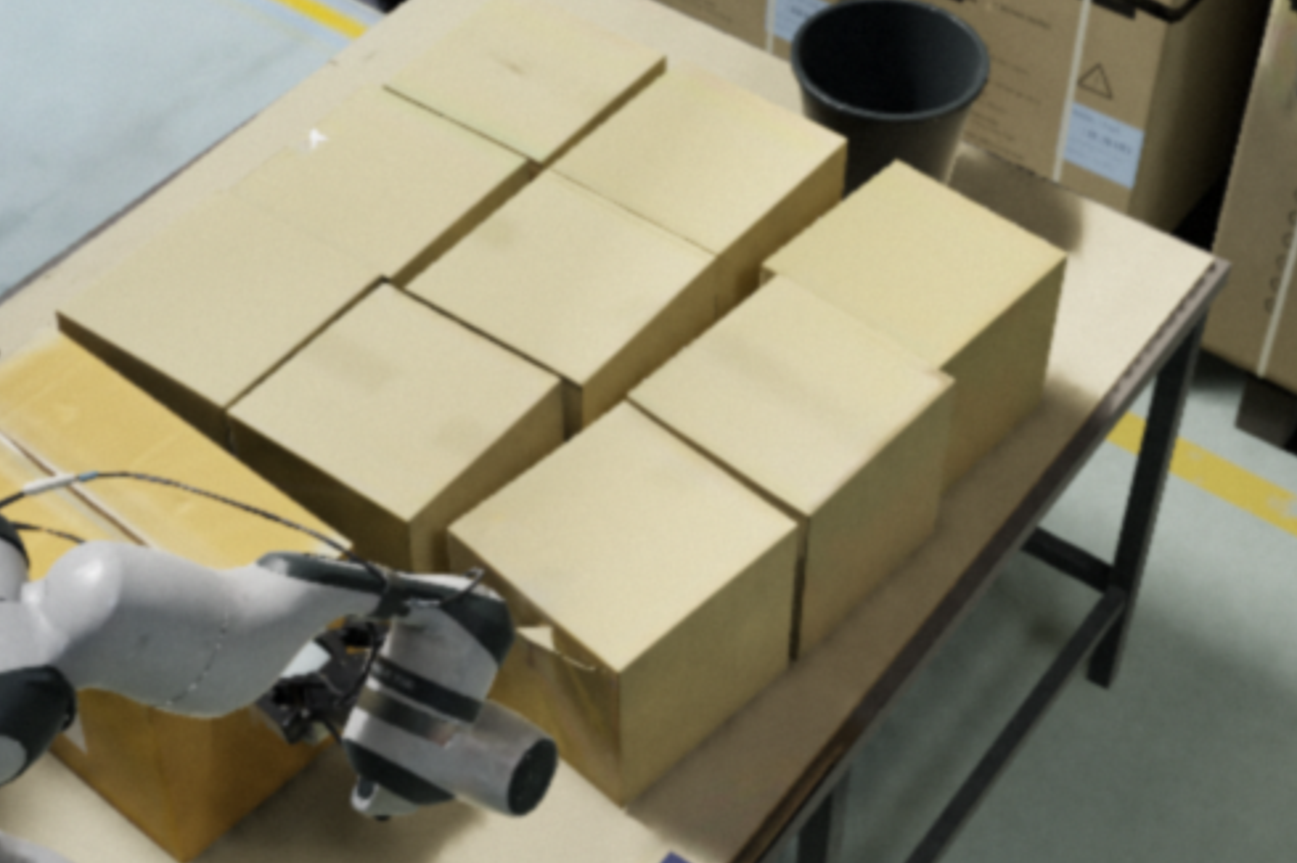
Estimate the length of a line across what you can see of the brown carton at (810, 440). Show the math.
Physical size ≈ 35.4 cm
Edge pixels: (717, 323), (905, 559)
Size in pixels = √((905 - 717)² + (559 - 323)²) = 302 px
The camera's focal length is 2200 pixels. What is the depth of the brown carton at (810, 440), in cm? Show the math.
Distance = focal length × physical size / size in pixels = 2200 × 35.4 / 302 = 257.9 cm
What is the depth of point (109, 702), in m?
2.115
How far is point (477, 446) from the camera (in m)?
2.339
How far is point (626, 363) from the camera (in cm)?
247.9
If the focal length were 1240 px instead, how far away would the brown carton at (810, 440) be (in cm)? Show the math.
Distance = focal length × physical size / size in pixels = 1240 × 35.4 / 302 = 145.4 cm
